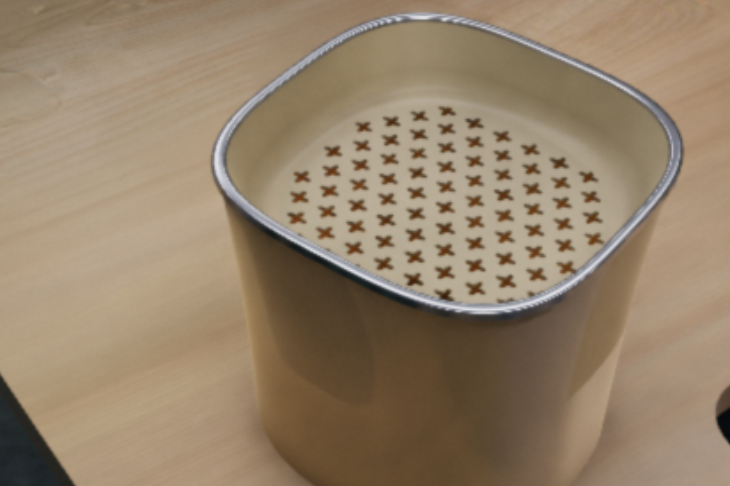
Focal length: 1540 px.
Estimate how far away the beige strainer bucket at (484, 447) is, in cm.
56.2
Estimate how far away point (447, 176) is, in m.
0.56
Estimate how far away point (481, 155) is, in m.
0.57
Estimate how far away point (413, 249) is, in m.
0.53
